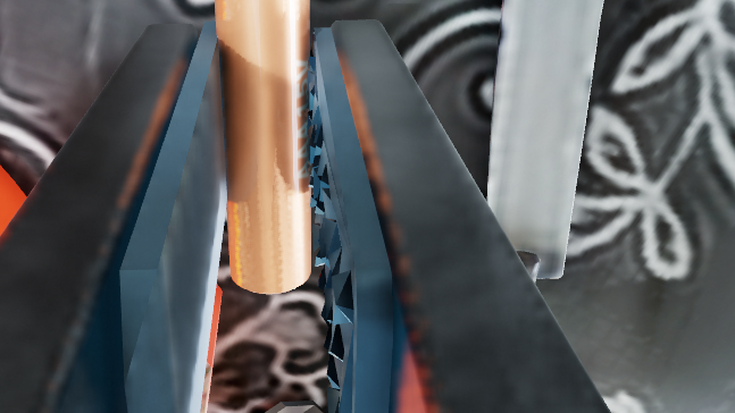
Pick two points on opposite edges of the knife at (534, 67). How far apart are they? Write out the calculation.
True span ≈ 1.5 cm
Opposite edges: (495, 61), (591, 77)
Apparent span = √((591 - 495)² + (77 - 61)²) = 97 px
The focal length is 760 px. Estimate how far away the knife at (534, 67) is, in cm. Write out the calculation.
Depth = focal length × true span / apparent span = 760 × 1.5 / 97 = 11.8 cm
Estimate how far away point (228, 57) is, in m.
0.081
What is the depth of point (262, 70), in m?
0.080
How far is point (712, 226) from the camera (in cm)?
13.6
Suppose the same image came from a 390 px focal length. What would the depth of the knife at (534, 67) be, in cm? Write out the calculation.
Depth = focal length × true span / apparent span = 390 × 1.5 / 97 = 6.0 cm
